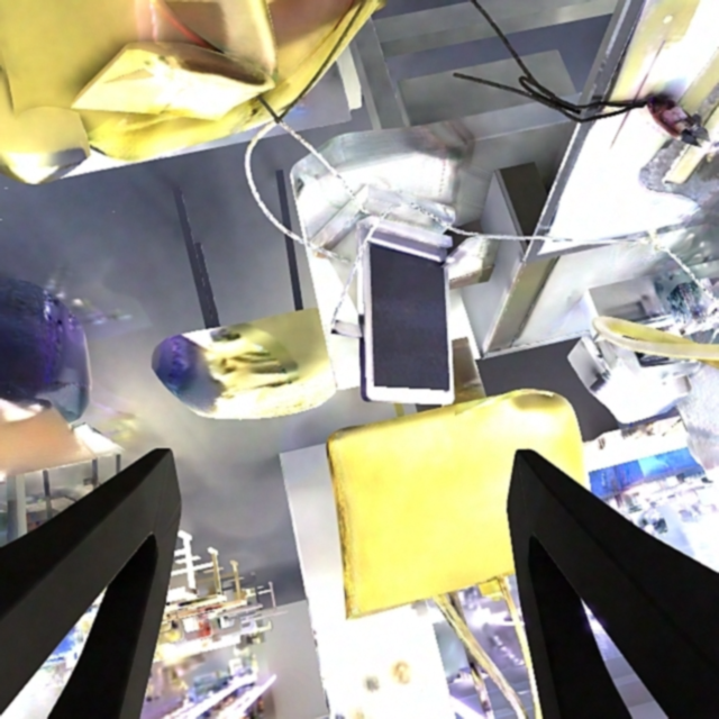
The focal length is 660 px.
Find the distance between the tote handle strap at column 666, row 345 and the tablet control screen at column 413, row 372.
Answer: 40.5 cm
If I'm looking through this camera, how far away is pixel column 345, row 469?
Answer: 110.1 cm
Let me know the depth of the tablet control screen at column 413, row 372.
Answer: 82.9 cm
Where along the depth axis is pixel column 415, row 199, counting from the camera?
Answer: 84.5 cm
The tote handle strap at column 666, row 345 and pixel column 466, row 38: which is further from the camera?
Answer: pixel column 466, row 38
